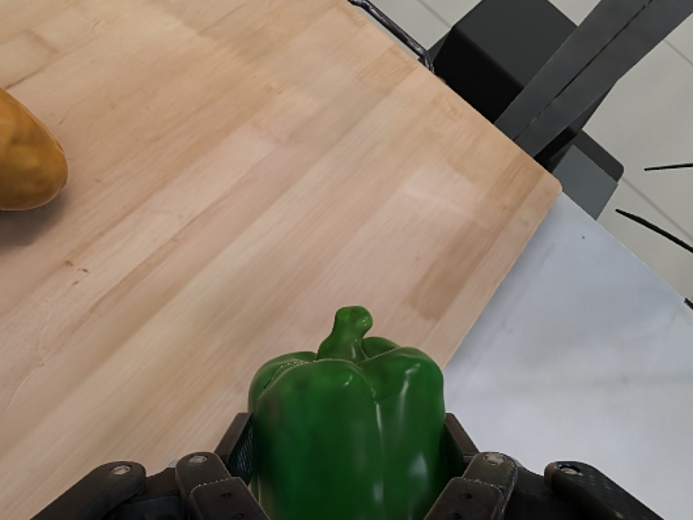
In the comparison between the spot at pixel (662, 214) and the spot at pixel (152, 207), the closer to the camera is the spot at pixel (152, 207).
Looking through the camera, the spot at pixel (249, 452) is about 15.7 cm away.
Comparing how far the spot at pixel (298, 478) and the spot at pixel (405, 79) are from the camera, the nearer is the spot at pixel (298, 478).
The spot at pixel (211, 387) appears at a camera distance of 22.5 cm.
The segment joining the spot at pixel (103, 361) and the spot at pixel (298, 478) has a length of 12.9 cm.
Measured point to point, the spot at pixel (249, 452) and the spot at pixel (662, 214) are 137.5 cm apart.
